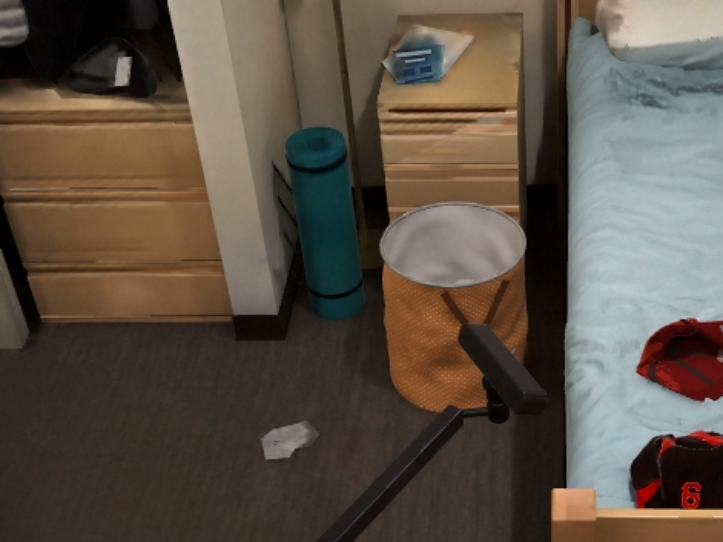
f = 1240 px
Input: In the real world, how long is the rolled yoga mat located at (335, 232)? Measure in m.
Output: about 0.59 meters
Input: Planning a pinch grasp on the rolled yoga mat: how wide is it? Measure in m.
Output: about 0.16 meters
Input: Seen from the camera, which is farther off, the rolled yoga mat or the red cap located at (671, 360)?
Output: the rolled yoga mat
